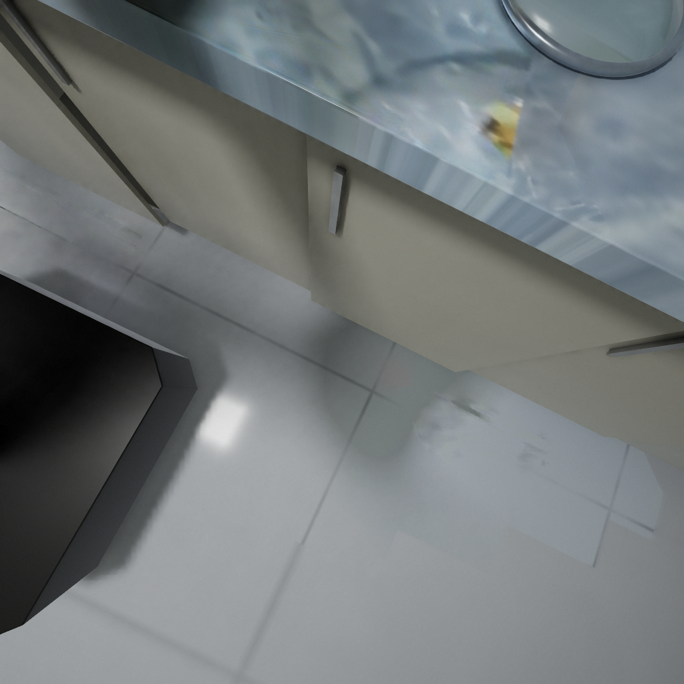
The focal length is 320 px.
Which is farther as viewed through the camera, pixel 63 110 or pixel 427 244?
pixel 63 110

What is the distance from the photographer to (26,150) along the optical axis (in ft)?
2.716

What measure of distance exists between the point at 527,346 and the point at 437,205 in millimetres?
336

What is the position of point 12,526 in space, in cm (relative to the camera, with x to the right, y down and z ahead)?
(-62.8, 35.2, 61.2)

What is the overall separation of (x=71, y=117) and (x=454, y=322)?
76.3cm

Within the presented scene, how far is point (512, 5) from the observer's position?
24.5 centimetres

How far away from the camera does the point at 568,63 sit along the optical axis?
244mm

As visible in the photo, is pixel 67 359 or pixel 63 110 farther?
pixel 67 359

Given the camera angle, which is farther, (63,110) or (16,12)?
(63,110)

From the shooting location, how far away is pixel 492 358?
67.4 centimetres

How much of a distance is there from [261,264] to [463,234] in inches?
25.17

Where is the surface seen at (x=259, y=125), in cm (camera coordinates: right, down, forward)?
(-10.0, -26.2, 38.8)

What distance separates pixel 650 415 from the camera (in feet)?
2.083

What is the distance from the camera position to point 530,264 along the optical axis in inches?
14.17

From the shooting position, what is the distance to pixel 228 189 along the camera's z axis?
57.4 centimetres

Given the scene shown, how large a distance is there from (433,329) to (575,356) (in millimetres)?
248

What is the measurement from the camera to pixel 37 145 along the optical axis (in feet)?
2.458
